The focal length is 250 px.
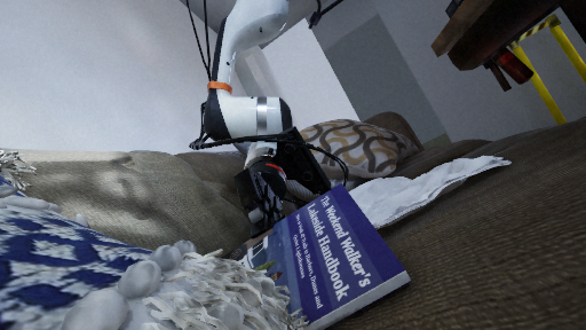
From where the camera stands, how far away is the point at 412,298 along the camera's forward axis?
0.554 feet

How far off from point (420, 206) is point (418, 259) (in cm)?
8.4

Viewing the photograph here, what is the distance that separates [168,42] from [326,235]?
1.87m

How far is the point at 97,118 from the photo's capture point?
2.958ft

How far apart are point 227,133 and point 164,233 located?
8.79 inches

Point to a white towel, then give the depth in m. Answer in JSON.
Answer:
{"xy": [383, 204], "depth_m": 0.362}

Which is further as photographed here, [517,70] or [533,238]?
[517,70]

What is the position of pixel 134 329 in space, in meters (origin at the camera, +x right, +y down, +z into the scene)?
(-0.056, 0.059, 0.091)

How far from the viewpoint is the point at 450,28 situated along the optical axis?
1.605 feet

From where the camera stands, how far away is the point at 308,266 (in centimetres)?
22.9

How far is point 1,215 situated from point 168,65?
1633 millimetres

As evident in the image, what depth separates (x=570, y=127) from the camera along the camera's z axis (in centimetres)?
26.6

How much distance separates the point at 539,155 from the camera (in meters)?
0.25

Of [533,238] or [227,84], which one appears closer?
[533,238]

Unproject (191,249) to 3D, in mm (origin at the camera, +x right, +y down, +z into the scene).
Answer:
(-71, 59, 180)

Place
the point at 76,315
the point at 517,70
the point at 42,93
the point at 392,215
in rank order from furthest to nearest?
the point at 42,93 > the point at 517,70 > the point at 392,215 > the point at 76,315

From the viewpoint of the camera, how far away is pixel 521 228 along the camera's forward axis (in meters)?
0.17

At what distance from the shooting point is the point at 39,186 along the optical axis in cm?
32.4
